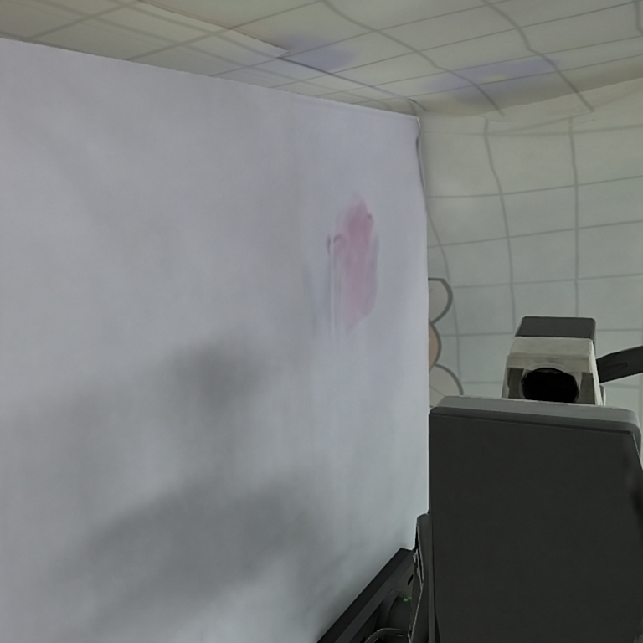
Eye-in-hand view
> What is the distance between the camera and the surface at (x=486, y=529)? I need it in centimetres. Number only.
17.1
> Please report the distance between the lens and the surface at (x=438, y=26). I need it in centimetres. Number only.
40.4
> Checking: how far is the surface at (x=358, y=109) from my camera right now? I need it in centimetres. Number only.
53.2
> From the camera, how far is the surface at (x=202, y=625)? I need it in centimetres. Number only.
39.5
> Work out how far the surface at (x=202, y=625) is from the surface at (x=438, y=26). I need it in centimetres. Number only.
39.6
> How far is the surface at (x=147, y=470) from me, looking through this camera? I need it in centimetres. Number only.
34.6
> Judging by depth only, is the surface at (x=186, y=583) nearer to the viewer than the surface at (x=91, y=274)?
no
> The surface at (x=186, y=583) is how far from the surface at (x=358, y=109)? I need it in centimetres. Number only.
37.7
